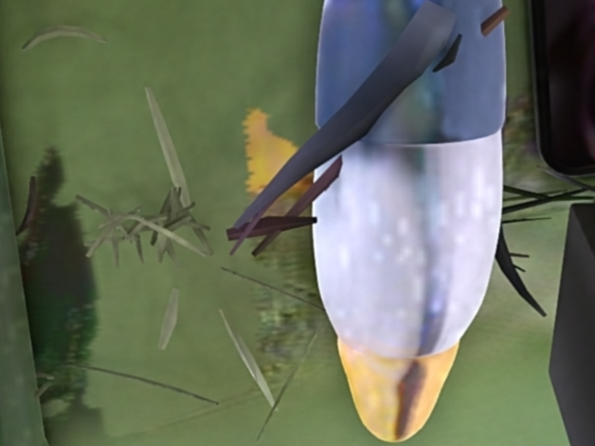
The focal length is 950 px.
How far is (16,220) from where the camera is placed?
10.86 inches

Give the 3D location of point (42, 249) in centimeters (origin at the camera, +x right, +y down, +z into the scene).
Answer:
(-7.3, 0.8, 27.8)

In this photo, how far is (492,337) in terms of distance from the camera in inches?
11.24

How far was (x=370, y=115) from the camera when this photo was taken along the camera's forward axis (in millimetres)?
219

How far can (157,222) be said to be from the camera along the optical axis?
266 mm

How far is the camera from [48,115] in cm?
26.7

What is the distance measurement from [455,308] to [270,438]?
8.8cm

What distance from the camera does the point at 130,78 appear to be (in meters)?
0.264

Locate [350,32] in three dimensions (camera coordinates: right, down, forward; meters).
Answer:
(0.012, -0.045, 0.222)

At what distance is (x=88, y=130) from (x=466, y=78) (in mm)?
109

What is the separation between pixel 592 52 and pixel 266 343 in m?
0.125

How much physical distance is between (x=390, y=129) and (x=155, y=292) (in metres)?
0.098

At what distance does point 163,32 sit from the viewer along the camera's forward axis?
260 mm

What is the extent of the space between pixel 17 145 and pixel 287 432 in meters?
0.117

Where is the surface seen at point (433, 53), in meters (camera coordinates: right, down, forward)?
(0.031, -0.039, 0.216)

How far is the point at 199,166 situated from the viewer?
10.66 inches

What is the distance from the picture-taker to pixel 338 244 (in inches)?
9.26
